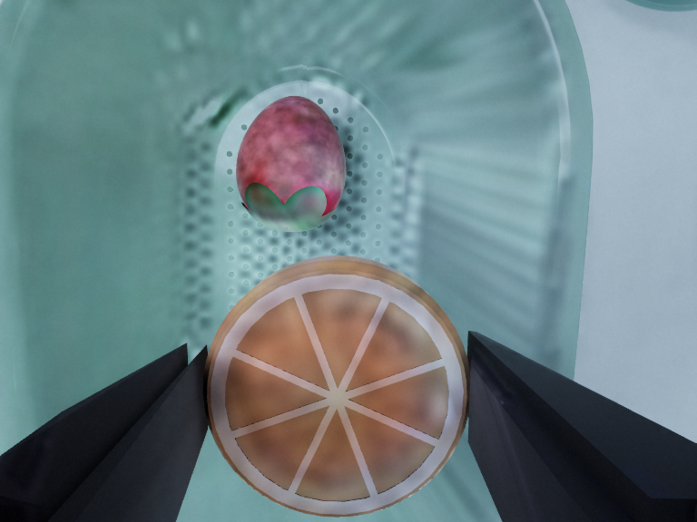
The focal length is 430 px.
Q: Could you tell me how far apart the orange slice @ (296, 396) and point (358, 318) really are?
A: Best guess: 21 millimeters.
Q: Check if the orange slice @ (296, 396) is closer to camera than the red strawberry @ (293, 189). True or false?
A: true
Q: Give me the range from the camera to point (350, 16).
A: It's about 176 millimeters away.
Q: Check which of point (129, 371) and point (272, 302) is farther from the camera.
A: point (129, 371)
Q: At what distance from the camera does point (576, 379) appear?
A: Around 235 millimeters.
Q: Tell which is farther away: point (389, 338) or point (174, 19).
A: point (174, 19)
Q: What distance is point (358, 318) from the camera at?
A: 86 millimeters or so.
